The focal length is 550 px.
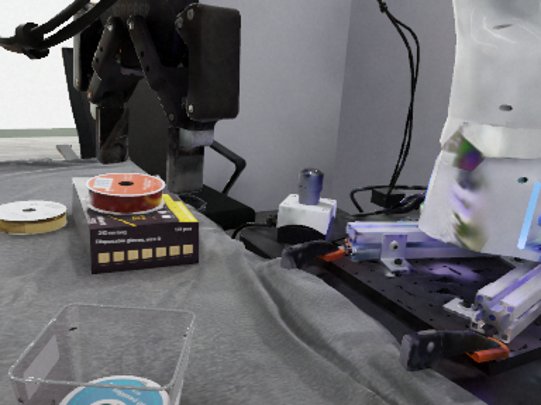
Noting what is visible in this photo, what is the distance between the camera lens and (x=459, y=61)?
60.6 cm

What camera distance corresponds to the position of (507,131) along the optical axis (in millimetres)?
579

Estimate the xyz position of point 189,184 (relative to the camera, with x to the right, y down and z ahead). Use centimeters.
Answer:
(-4.8, -1.0, 32.8)

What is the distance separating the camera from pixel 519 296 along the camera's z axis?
540 millimetres

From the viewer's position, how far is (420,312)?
1.917 ft

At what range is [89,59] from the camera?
0.39 metres

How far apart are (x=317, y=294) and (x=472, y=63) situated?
29.8 centimetres

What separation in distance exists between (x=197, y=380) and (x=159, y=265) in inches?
9.55

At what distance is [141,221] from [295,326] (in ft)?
0.79

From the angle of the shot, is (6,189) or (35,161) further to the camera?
(35,161)

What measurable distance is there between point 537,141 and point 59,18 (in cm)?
51.5

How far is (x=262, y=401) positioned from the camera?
446 millimetres

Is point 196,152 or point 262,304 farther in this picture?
point 262,304

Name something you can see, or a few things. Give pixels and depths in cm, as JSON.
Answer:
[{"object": "black glove box", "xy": [120, 251], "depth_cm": 66.3}, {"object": "red ribbon spool", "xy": [126, 189], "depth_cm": 70.5}]

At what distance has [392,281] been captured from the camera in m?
0.66

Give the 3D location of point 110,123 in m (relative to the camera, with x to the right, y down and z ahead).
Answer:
(-0.109, -0.054, 0.379)

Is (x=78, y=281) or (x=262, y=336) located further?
(x=78, y=281)

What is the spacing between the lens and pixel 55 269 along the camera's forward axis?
666 millimetres
